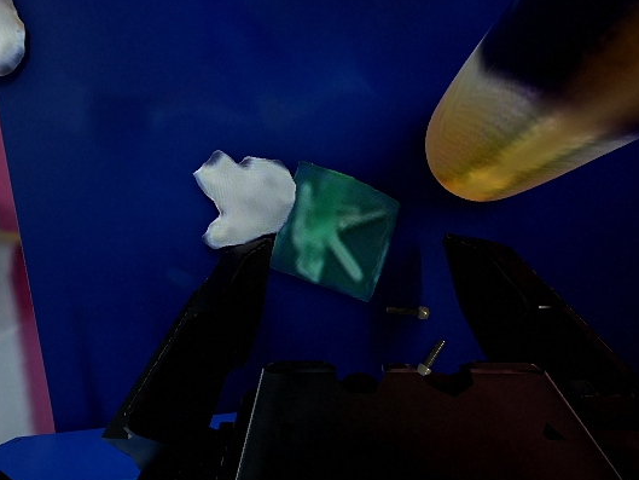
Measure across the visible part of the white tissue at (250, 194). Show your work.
Physical size ≈ 4.2 cm
Endpoints: (212, 200), (295, 189)
Apparent size = sqrt((295 - 212)^2 + (200 - 189)^2) = 84 px
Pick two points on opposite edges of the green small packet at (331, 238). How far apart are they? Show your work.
Physical size ≈ 5.7 cm
Endpoints: (316, 284), (353, 177)
Apparent size = sqrt((353 - 316)^2 + (284 - 177)^2) = 113 px
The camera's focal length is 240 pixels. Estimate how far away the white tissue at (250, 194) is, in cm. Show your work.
Distance from the camera = focal length * physical size / apparent size = 240 * 4.2 / 84 = 12.0 cm
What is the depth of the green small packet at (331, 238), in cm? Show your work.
Distance from the camera = focal length * physical size / apparent size = 240 * 5.7 / 113 = 12.1 cm
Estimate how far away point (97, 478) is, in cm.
9.0
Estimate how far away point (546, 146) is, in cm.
6.9
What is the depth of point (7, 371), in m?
0.157
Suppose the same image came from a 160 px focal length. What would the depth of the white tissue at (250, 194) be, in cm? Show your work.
Distance from the camera = focal length * physical size / apparent size = 160 * 4.2 / 84 = 8.0 cm
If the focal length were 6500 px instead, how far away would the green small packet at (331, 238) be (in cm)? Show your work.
Distance from the camera = focal length * physical size / apparent size = 6500 * 5.7 / 113 = 327.9 cm
